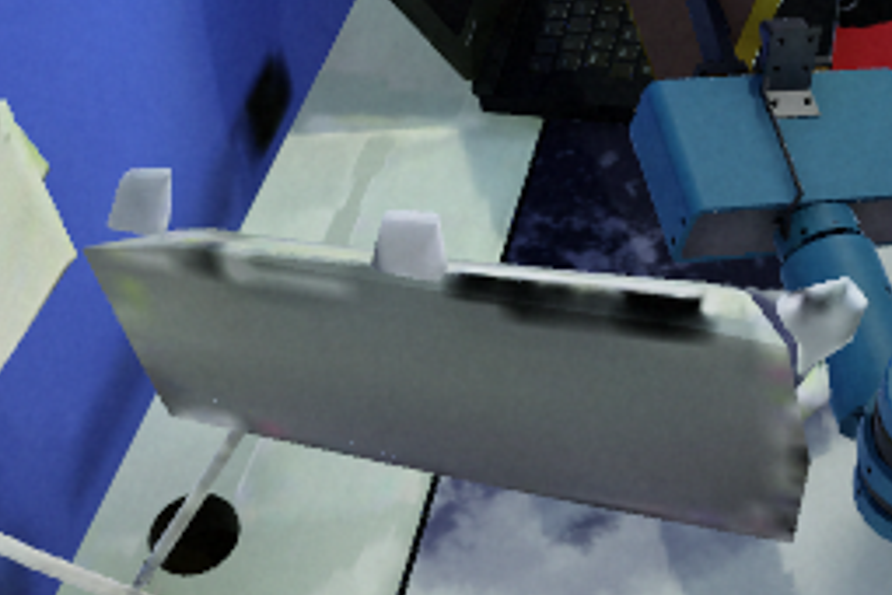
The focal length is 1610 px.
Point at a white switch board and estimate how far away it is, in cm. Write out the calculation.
Pixel: (652, 442)
Edge pixels: (105, 291), (814, 409)
Span in the image = sqrt((814 - 105)^2 + (409 - 291)^2) = 719 px
Actual span ≈ 23.4 cm
Distance from the camera = focal length * actual span / span in the image = 1610 * 23.4 / 719 = 52.4 cm
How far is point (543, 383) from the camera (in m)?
0.51
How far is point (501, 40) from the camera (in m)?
1.14
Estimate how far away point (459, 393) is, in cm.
52.6
